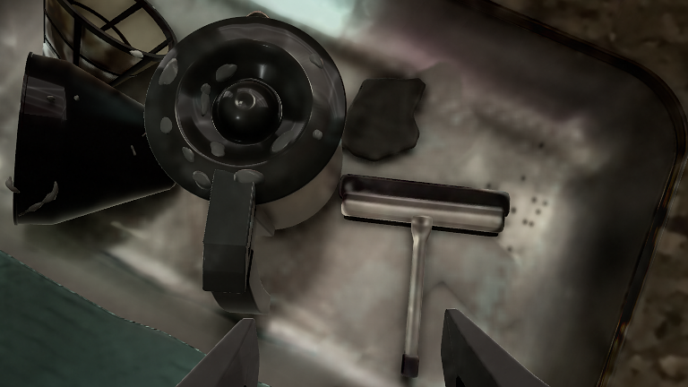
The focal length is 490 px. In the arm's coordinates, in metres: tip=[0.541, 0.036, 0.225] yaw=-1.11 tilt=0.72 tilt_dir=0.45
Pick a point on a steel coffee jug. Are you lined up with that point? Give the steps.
Steel coffee jug: at (206, 122)
Spot straight below the gripper: (342, 312)
Offset right in the image ≈ -0.089 m
Offset up in the image ≈ 0.127 m
Image right, in the arm's axes = (cos(yaw), sin(yaw)) = (cos(-1.11), sin(-1.11)) = (0.445, -0.896)
Image up, in the arm's axes = (-sin(yaw), cos(yaw)) = (0.896, 0.445)
Move = offset right · image right + offset up · image up = -0.089 · (0.445, -0.896) + 0.127 · (0.896, 0.445) = (0.074, 0.136) m
Goal = tip + move = (0.541, 0.036) + (0.074, 0.136) = (0.615, 0.172) m
Distance to move = √(0.074² + 0.136²) = 0.155 m
Lined up (within 0.02 m)? 0.155 ≥ 0.02, so no
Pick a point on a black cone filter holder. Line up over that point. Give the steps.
Black cone filter holder: at (101, 124)
Spot straight below the gripper: (342, 312)
Offset right in the image ≈ -0.174 m
Offset up in the image ≈ 0.138 m
Image right, in the arm's axes = (cos(yaw), sin(yaw)) = (cos(-1.11), sin(-1.11)) = (0.445, -0.896)
Image up, in the arm's axes = (-sin(yaw), cos(yaw)) = (0.896, 0.445)
Move = offset right · image right + offset up · image up = -0.174 · (0.445, -0.896) + 0.138 · (0.896, 0.445) = (0.046, 0.217) m
Goal = tip + move = (0.541, 0.036) + (0.046, 0.217) = (0.587, 0.253) m
Distance to move = √(0.046² + 0.217²) = 0.222 m
Lined up already (within 0.02 m)? 0.222 ≥ 0.02, so no
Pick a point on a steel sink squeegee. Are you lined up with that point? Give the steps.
Steel sink squeegee: at (423, 202)
Spot straight below the gripper: (342, 312)
Offset right in the image ≈ 0.072 m
Offset up in the image ≈ 0.093 m
Image right, in the arm's axes = (cos(yaw), sin(yaw)) = (cos(-1.11), sin(-1.11)) = (0.445, -0.896)
Image up, in the arm's axes = (-sin(yaw), cos(yaw)) = (0.896, 0.445)
Move = offset right · image right + offset up · image up = 0.072 · (0.445, -0.896) + 0.093 · (0.896, 0.445) = (0.115, -0.023) m
Goal = tip + move = (0.541, 0.036) + (0.115, -0.023) = (0.656, 0.013) m
Distance to move = √(0.115² + (-0.023)²) = 0.117 m
Lined up (within 0.02 m)? 0.117 ≥ 0.02, so no
